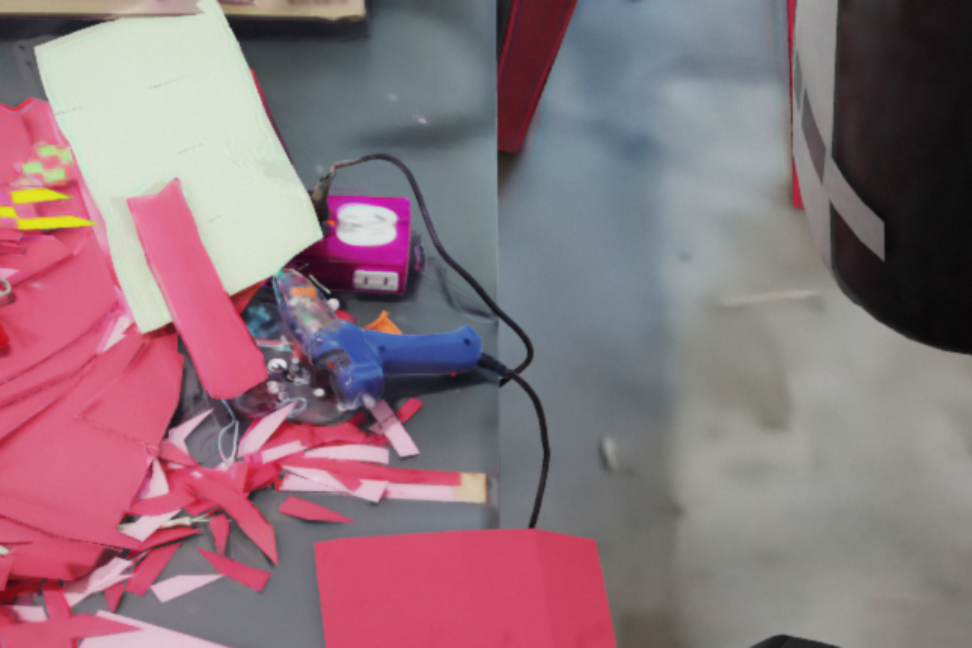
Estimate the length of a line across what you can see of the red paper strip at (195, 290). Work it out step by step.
True size ≈ 3.8 cm
Edges: (165, 305), (221, 279)
Apparent size = √((221 - 165)² + (305 - 279)²) = 62 px
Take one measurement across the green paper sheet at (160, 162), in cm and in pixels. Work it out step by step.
True size ≈ 12.6 cm
Edges: (89, 190), (268, 120)
Apparent size = √((268 - 89)² + (190 - 120)²) = 192 px
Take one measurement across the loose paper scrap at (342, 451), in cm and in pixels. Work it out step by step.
True size ≈ 4.6 cm
Edges: (312, 449), (388, 455)
Apparent size = √((388 - 312)² + (455 - 449)²) = 76 px
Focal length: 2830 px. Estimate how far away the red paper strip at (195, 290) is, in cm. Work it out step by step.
Distance from the camera = focal length × true size / apparent size = 2830 × 3.8 / 62 = 173.5 cm
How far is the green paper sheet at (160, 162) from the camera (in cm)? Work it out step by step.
Distance from the camera = focal length × true size / apparent size = 2830 × 12.6 / 192 = 185.7 cm
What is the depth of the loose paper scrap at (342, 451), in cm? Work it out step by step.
Distance from the camera = focal length × true size / apparent size = 2830 × 4.6 / 76 = 171.3 cm
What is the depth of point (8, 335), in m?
1.74
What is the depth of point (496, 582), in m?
1.63
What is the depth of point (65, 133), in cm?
188.4
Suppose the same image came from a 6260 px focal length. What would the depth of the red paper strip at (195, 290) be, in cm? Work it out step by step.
Distance from the camera = focal length × true size / apparent size = 6260 × 3.8 / 62 = 383.7 cm
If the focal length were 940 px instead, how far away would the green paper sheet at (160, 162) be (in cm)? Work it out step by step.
Distance from the camera = focal length × true size / apparent size = 940 × 12.6 / 192 = 61.7 cm
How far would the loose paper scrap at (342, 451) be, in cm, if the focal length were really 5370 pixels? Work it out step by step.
Distance from the camera = focal length × true size / apparent size = 5370 × 4.6 / 76 = 325.0 cm
